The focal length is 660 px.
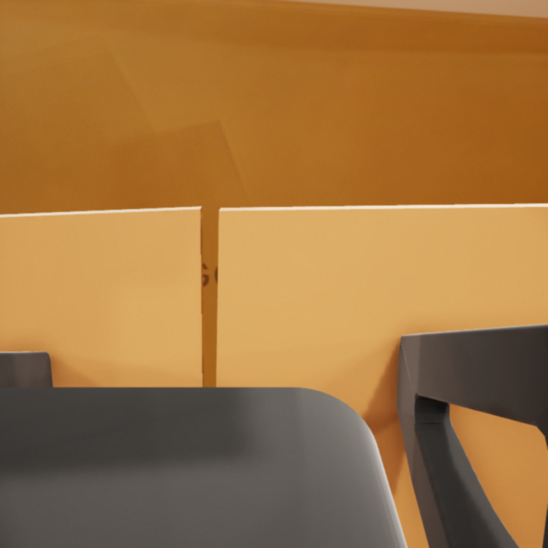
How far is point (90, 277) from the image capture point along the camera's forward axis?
119mm

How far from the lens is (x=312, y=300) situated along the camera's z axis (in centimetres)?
11.9

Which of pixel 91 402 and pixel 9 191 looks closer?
pixel 91 402

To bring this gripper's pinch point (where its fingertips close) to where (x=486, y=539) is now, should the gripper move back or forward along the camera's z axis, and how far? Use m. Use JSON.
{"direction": "back", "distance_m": 0.032}

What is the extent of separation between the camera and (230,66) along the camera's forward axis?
0.67 metres

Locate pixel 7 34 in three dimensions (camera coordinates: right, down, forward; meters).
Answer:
(-0.282, -0.253, 0.698)

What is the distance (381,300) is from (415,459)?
0.03 meters

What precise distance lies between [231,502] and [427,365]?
0.242 feet

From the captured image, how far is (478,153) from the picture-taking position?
0.66m

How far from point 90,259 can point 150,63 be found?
0.61 meters

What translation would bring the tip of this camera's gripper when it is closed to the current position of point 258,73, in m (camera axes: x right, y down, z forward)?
(-0.006, -0.221, 0.539)

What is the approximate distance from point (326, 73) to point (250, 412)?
2.108ft

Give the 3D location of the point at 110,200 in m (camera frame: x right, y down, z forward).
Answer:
(-0.199, -0.089, 0.805)

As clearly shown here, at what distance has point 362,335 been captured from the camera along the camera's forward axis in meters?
0.12

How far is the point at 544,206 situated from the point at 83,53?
2.177 feet

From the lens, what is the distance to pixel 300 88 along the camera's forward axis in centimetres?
66.2

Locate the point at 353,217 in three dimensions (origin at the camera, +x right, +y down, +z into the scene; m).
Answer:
(0.014, -0.010, 0.116)

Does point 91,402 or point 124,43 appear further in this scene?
point 124,43

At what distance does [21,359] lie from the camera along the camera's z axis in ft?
0.35

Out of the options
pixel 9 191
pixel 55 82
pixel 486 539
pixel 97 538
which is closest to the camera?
pixel 97 538

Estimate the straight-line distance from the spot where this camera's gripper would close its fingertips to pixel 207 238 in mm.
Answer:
691

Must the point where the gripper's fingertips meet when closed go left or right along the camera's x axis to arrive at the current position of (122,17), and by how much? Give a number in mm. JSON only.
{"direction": "left", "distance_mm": 142}

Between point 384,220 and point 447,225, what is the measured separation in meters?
0.01

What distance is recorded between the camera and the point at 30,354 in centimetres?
11.2

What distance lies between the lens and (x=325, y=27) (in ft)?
2.03

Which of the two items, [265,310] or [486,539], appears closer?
[486,539]

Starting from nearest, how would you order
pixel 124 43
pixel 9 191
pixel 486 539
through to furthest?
pixel 486 539
pixel 124 43
pixel 9 191
